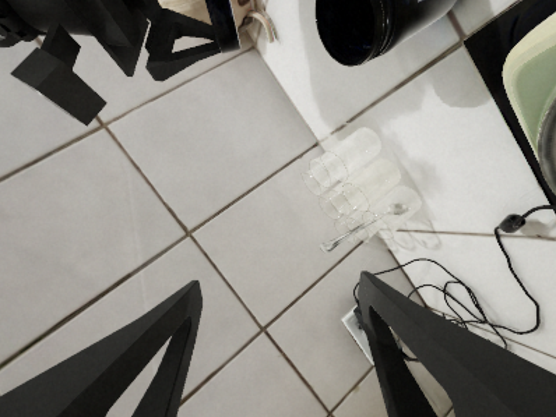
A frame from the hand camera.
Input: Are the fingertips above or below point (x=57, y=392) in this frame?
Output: In the frame, the fingertips are above point (x=57, y=392).
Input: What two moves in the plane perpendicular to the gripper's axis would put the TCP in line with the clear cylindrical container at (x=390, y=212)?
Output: To line the gripper up with the clear cylindrical container at (x=390, y=212) in its own frame, it should move 144 mm right and 73 mm down.
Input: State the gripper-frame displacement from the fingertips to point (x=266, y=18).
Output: It needs 20 mm left, 166 mm up and 371 mm forward.
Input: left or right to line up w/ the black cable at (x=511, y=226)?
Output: Right!
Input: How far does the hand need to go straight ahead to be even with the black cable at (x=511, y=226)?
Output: 115 mm along the approach axis.
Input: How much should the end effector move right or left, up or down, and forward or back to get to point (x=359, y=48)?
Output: The move is 65 mm right, 108 mm up and 155 mm forward.
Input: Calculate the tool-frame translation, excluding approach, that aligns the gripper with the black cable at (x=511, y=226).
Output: The alignment correction needed for the black cable at (x=511, y=226) in the gripper's frame is 214 mm right and 38 mm down.
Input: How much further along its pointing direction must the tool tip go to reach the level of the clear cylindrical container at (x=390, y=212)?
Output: 213 mm along the approach axis.
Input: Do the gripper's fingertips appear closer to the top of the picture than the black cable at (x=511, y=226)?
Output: No.
